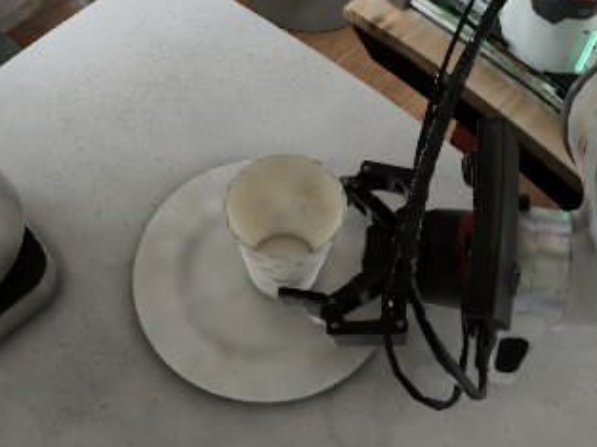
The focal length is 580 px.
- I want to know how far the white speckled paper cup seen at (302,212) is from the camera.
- About 48.4 cm.
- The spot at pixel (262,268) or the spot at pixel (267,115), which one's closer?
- The spot at pixel (262,268).
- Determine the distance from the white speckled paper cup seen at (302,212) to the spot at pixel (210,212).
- About 9.2 cm.
